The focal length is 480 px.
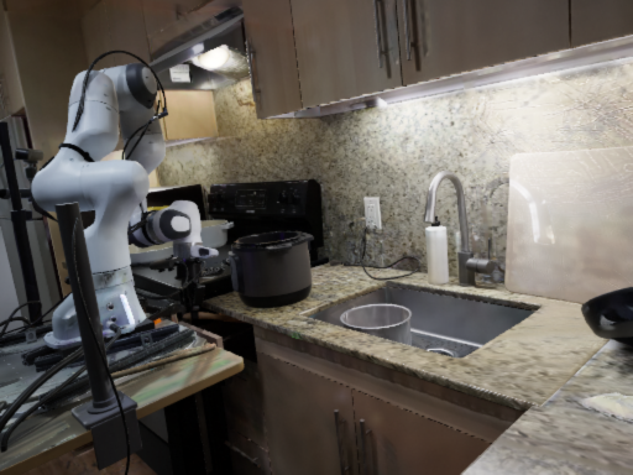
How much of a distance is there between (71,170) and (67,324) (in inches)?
13.37

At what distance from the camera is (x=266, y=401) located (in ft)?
4.777

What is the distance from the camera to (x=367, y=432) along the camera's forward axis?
1113 millimetres

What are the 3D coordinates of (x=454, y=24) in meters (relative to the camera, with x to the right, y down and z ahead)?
(0.307, -0.475, 1.076)

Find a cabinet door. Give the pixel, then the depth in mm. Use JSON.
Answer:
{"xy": [301, 429], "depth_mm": 1343}

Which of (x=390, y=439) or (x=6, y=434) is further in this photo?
(x=390, y=439)

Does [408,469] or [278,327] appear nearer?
[408,469]

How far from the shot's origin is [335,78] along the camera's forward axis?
1.380 metres

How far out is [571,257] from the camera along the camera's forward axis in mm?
1212

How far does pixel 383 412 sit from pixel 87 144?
0.909m

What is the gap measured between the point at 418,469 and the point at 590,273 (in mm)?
624

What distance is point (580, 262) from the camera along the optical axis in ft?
3.925

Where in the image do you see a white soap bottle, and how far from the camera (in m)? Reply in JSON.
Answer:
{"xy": [438, 245], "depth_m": 1.470}

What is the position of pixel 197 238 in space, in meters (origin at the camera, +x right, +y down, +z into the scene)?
(-0.362, 0.002, 1.464)

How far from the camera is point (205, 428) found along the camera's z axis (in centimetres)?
164.6

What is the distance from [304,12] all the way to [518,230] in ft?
2.872

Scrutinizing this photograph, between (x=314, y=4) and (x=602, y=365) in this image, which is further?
(x=314, y=4)

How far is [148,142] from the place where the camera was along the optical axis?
1337 millimetres

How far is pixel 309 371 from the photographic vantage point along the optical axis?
126.4cm
